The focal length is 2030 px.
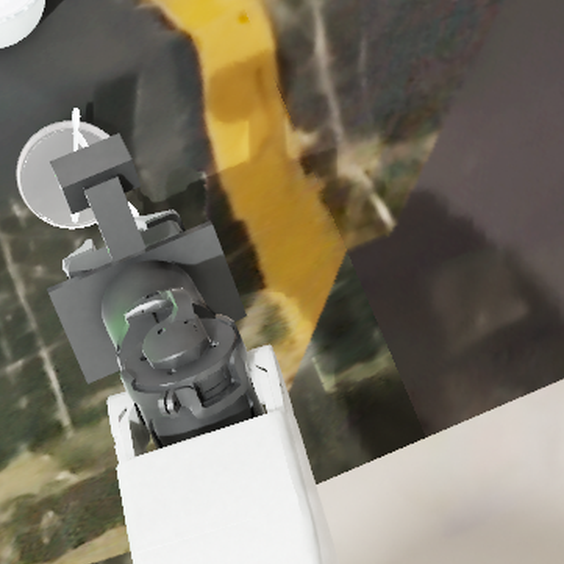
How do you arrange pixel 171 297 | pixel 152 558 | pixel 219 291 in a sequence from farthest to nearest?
pixel 219 291
pixel 171 297
pixel 152 558

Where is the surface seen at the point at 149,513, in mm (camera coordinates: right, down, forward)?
(-66, 115, 1010)

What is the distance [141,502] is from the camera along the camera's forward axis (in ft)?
3.332

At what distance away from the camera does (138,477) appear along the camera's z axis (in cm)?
102.7

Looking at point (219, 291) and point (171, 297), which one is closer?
point (171, 297)

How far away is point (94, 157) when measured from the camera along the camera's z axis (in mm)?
1143

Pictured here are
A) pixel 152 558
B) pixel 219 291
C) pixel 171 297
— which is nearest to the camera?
pixel 152 558

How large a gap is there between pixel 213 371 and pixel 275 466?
0.229ft

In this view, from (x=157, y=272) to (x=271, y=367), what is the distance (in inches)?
5.01

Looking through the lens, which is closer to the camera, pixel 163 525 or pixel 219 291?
pixel 163 525

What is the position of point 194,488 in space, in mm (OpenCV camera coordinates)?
(-43, 103, 1013)

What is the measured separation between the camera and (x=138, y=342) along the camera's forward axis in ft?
3.693

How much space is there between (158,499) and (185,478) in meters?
0.017

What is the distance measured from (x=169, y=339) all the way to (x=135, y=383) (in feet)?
0.099

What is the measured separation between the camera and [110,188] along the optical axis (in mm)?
1138

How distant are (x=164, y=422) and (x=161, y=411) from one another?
25mm

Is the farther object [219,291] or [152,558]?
[219,291]

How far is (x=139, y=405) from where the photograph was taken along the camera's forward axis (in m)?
1.072

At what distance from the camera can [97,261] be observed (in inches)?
46.94

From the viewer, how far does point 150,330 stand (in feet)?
3.563

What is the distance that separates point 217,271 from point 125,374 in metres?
0.147

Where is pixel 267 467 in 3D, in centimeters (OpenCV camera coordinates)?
(-0.7, 9.2, 100.9)

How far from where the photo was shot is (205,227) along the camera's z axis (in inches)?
46.49
